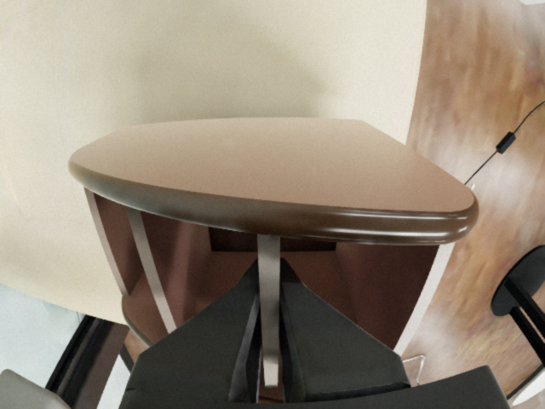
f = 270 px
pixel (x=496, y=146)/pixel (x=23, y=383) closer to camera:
pixel (x=23, y=383)
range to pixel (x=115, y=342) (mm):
601
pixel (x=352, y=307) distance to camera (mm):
147
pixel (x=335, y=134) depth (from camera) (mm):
116
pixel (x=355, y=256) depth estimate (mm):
148
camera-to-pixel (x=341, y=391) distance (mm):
36
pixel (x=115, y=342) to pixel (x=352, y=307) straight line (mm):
736
